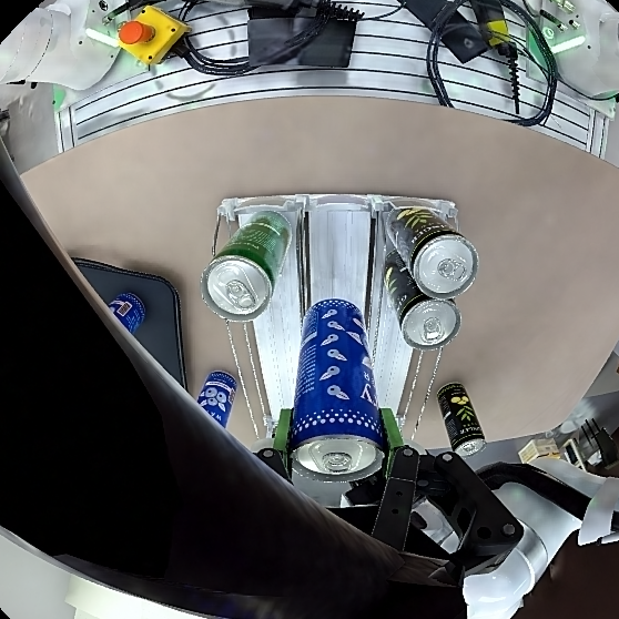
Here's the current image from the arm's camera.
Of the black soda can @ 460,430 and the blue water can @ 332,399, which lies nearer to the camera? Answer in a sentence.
The nearer one is the blue water can.

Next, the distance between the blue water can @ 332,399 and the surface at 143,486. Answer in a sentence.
It comes to 135 millimeters.

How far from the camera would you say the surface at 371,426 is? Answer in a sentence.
The depth is 139 millimeters.

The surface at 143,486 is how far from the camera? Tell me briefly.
19 millimeters from the camera.

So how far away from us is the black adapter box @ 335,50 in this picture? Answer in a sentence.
I'd say 299 millimeters.

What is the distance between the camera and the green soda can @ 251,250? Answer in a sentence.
The green soda can @ 251,250 sits about 199 millimeters away.

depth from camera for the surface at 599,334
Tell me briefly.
Roughly 362 millimeters from the viewpoint.

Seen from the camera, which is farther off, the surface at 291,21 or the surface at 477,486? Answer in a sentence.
That's the surface at 291,21.

